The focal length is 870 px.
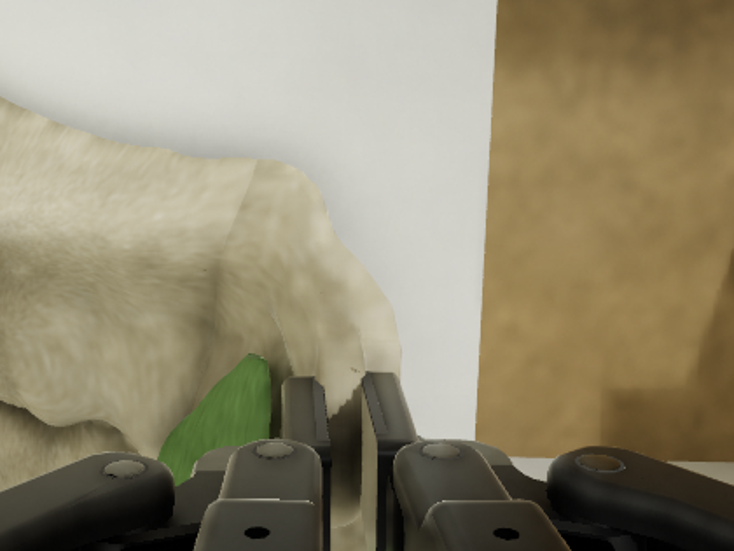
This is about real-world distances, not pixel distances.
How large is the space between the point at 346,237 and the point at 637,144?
788 mm

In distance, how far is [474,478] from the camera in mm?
105

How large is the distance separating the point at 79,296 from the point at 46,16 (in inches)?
2.62

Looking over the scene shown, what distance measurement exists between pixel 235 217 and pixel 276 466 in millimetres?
97

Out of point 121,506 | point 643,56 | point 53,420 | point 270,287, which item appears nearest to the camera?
point 121,506

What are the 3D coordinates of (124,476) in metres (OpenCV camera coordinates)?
(-0.029, 0.024, 0.101)

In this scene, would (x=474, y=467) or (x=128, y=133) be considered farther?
(x=128, y=133)

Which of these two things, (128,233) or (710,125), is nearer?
(128,233)

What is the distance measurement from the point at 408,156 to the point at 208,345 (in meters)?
0.067

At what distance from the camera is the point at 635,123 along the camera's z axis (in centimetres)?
93.5

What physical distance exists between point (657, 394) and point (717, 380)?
0.220ft

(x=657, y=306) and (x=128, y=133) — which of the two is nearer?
(x=128, y=133)

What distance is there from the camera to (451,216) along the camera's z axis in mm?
219

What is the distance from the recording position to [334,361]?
0.149 metres

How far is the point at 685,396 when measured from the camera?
101.3cm

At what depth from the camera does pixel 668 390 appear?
101.0cm

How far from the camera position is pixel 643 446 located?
3.358 ft

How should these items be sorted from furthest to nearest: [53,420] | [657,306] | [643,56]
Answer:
1. [657,306]
2. [643,56]
3. [53,420]

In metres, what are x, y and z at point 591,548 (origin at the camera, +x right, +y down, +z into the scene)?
(0.026, 0.031, 0.103)

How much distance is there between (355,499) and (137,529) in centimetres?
5.5

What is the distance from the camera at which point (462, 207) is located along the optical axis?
0.219 meters

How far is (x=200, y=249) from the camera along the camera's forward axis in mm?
191

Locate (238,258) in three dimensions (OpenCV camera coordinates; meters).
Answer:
(-0.028, -0.004, 0.188)
